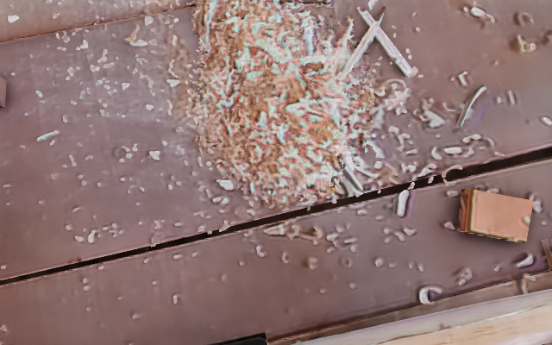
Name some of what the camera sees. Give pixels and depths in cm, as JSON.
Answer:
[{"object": "splinter", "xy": [367, 41], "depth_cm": 34.5}, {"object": "small wood block", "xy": [475, 203], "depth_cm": 32.4}]

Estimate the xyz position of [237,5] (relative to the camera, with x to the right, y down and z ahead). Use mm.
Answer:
(-33, -144, 338)

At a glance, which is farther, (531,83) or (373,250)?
(531,83)

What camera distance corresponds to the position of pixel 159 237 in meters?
0.32

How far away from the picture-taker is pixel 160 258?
317 millimetres

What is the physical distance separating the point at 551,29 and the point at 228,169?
0.33 meters

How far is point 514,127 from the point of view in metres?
0.35

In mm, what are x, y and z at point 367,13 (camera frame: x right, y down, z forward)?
(82, -143, 352)

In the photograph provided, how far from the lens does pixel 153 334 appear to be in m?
0.31

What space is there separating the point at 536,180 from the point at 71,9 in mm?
435

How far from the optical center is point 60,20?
1.123 feet

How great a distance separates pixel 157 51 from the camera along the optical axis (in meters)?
0.34

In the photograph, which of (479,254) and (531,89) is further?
(531,89)

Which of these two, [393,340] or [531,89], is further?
[531,89]

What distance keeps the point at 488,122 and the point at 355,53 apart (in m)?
0.14

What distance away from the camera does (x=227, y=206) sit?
1.074 feet

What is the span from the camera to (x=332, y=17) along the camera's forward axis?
13.82 inches

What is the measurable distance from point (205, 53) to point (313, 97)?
99mm
